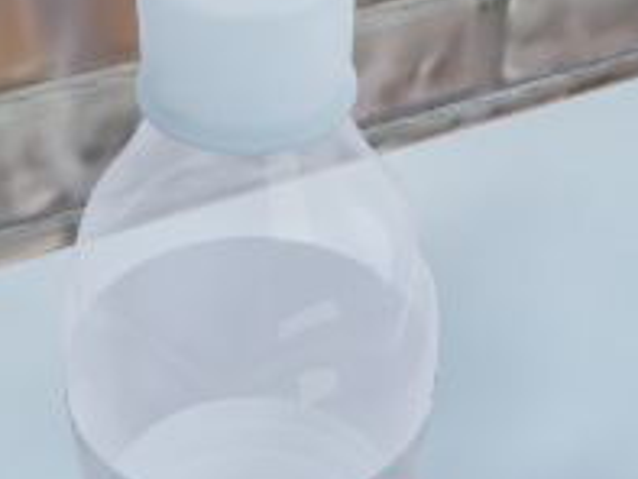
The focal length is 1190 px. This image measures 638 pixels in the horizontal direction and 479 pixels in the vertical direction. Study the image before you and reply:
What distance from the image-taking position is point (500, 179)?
0.50 m

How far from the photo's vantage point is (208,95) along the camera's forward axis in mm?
161

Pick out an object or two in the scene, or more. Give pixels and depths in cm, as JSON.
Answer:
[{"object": "clear water bottle", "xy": [263, 296], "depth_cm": 17.4}]

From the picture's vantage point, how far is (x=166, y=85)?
0.539 ft

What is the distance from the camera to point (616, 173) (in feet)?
1.65

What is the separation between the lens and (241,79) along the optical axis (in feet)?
0.52
